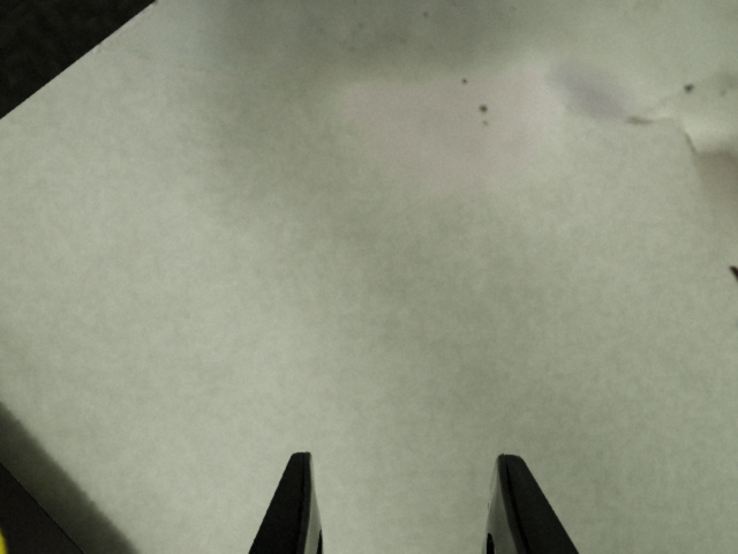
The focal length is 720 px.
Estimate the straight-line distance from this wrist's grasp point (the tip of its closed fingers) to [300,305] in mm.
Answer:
159

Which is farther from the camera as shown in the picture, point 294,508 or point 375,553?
point 375,553

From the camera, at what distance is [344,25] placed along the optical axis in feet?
0.913

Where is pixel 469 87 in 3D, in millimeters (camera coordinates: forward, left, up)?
(282, -39, 74)

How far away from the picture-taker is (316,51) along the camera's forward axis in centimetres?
27.7

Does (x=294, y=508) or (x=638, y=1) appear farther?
(x=638, y=1)

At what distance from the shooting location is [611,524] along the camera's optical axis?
0.288 meters

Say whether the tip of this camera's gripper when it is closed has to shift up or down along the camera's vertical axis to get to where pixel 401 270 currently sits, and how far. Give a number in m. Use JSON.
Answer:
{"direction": "up", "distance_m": 0.037}

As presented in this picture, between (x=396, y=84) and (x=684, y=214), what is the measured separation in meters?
0.126

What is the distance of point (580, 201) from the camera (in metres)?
0.286

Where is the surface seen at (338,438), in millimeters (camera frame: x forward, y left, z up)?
(279, 12, -62)

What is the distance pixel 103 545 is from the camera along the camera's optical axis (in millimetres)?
272

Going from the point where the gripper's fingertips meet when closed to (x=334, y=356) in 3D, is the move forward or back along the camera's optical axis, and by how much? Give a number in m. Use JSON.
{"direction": "forward", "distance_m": 0.155}

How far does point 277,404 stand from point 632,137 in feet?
0.571

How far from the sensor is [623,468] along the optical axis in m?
0.288

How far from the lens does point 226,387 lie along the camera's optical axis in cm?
27.5

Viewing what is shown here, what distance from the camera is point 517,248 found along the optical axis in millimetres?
284

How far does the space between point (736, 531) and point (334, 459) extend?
164 millimetres

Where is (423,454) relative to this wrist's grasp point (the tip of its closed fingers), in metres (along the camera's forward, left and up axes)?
(0.158, -0.016, -0.034)

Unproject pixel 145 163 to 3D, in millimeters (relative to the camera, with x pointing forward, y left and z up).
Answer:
(273, 84, 43)

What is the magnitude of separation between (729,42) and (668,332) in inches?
4.67

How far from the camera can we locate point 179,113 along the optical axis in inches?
10.76

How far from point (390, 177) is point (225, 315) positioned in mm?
83

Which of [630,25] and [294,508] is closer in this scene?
[294,508]

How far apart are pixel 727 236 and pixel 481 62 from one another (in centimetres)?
12.0
